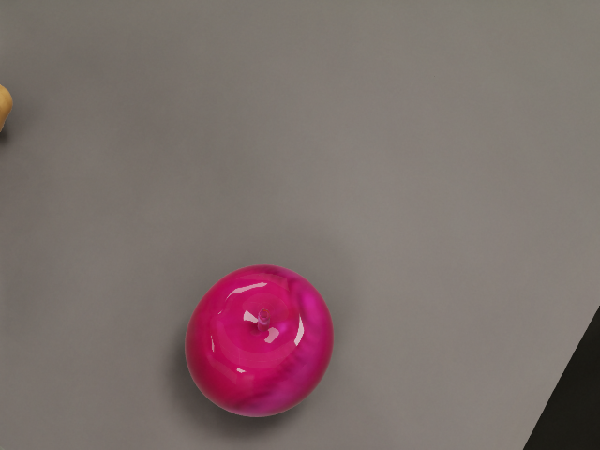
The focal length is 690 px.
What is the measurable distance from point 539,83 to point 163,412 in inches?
14.36

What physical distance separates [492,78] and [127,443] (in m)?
0.37

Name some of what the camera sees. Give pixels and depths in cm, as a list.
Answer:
- glossy pink apple (273, 367): 34.1 cm

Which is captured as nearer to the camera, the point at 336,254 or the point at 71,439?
the point at 71,439

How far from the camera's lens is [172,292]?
1.391 ft

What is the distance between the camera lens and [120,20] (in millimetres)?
518

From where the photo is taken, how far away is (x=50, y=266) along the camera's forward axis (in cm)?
42.4

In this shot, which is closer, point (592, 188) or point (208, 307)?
point (208, 307)

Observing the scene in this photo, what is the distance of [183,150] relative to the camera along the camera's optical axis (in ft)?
1.55

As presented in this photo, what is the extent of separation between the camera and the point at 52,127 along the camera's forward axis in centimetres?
47.0

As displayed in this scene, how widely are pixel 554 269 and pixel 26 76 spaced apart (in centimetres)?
38.7

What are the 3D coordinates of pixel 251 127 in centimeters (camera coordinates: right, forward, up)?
(-3.4, 48.5, 6.8)

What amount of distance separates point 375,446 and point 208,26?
0.33 metres

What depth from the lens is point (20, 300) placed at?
413 millimetres

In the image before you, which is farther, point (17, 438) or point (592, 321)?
point (592, 321)

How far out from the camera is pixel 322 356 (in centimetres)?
35.4

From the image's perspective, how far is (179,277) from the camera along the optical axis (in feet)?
1.41

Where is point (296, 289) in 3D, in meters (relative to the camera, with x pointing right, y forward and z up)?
(-0.002, 0.360, -0.034)
